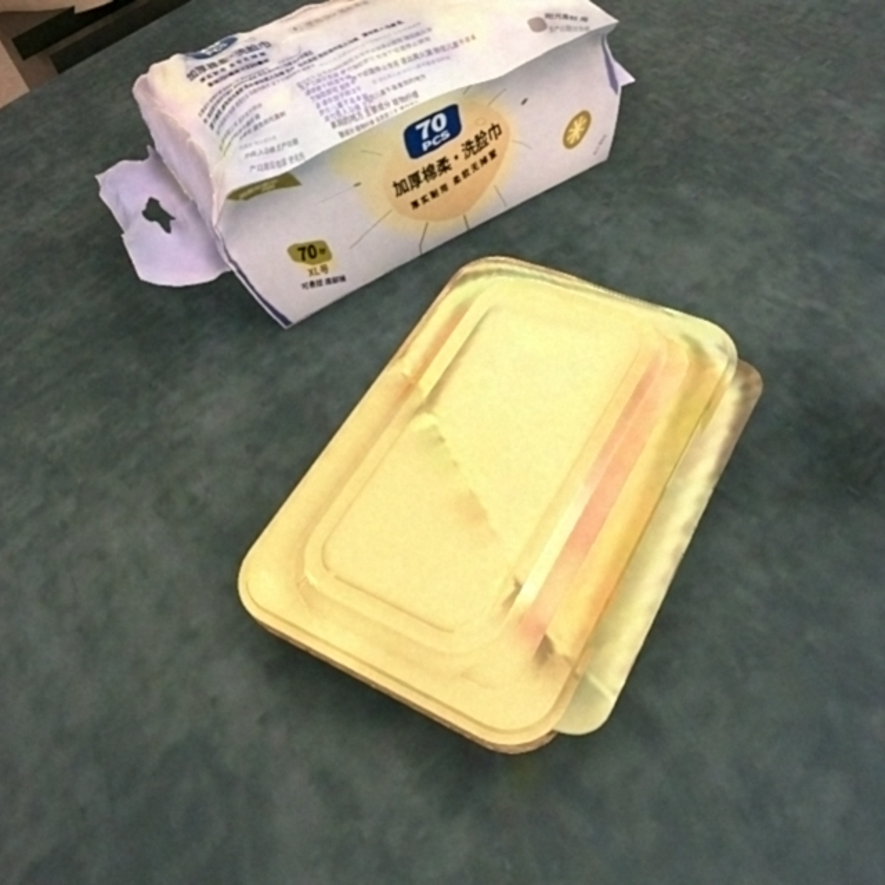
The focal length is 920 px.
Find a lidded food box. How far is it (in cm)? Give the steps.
Location: (422, 516)
Opposite edges: (357, 405), (673, 575)
Apparent size = sqrt((673 - 357)**2 + (575 - 405)**2) = 359 px
Real size ~ 14.2 cm
Depth = focal length * real size / apparent size = 920 * 14.2 / 359 = 36.4 cm
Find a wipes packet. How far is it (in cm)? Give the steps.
Location: (329, 114)
Opposite edges: (124, 242), (603, 11)
Apparent size = sqrt((603 - 124)**2 + (242 - 11)**2) = 532 px
Real size ~ 25.4 cm
Depth = focal length * real size / apparent size = 920 * 25.4 / 532 = 43.9 cm
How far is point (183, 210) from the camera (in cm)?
45.2
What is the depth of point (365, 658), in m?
0.314
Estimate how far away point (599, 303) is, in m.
0.382
